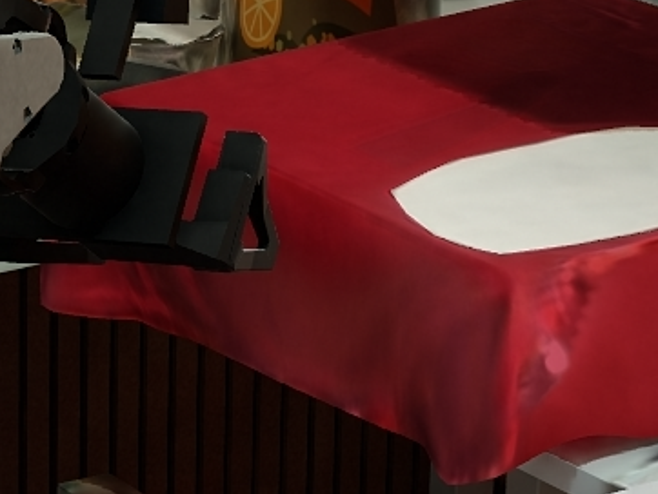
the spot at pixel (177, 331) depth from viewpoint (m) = 2.43
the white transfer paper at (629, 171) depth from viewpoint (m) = 2.32
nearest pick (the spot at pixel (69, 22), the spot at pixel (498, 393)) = spot at pixel (498, 393)
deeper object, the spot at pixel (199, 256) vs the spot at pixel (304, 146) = spot at pixel (304, 146)
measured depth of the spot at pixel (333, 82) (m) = 2.48
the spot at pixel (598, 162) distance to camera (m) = 2.34
